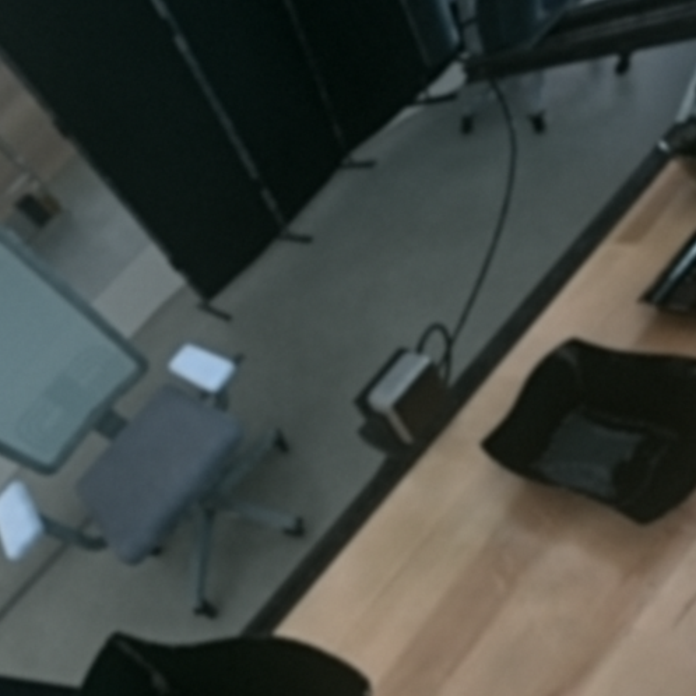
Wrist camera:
**Range to the spot at pixel (118, 604)?**
Roughly 47.0in.

**What's the as-the-crow-flies distance from the spot at pixel (118, 604) to the spot at pixel (538, 62)?**
Roughly 64.3in.

**Which has the larger depth value, the spot at pixel (681, 214) or the spot at pixel (495, 313)?**
The spot at pixel (495, 313).

**Find the distance between the spot at pixel (343, 372) and the camera.**
Roughly 61.8in.

**Estimate depth: the spot at pixel (352, 394).**
Roughly 57.8in.

**What's the z-distance of the spot at pixel (674, 658) from the camera?**
Roughly 6.2in.

